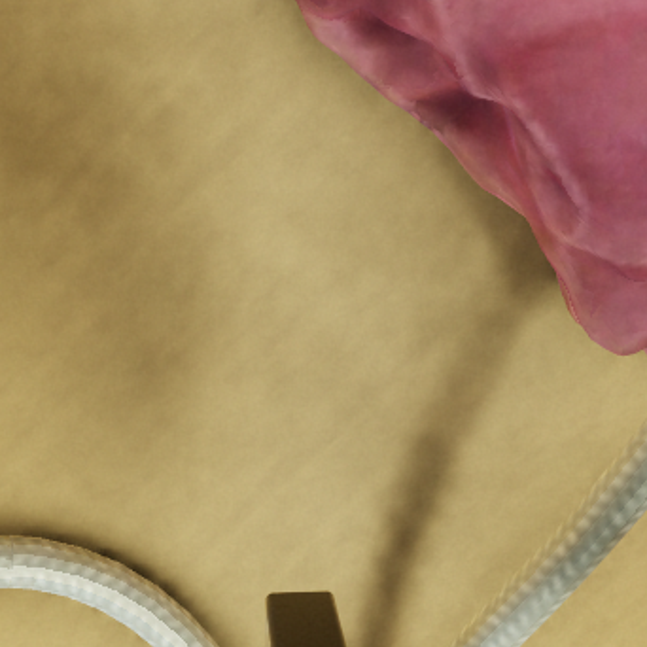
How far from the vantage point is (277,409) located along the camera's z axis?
199 millimetres

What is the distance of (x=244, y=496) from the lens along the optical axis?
8.01 inches

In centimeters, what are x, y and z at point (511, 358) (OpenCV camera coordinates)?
(2.4, 0.4, 20.3)

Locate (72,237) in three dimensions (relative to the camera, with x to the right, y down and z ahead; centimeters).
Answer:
(-2.9, -1.0, 18.6)

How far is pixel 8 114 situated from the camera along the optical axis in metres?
0.179

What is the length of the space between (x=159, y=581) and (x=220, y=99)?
64 millimetres

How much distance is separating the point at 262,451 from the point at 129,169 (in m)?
0.041

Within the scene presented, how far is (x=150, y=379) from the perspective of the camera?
19.5 cm

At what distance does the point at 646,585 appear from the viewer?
0.725 ft

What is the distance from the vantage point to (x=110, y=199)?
7.28 inches

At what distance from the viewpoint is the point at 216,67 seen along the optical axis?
0.181 meters

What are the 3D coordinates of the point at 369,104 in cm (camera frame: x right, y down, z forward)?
(0.5, -2.5, 18.6)

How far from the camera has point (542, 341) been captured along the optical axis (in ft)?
0.665

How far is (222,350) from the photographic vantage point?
19.5 cm
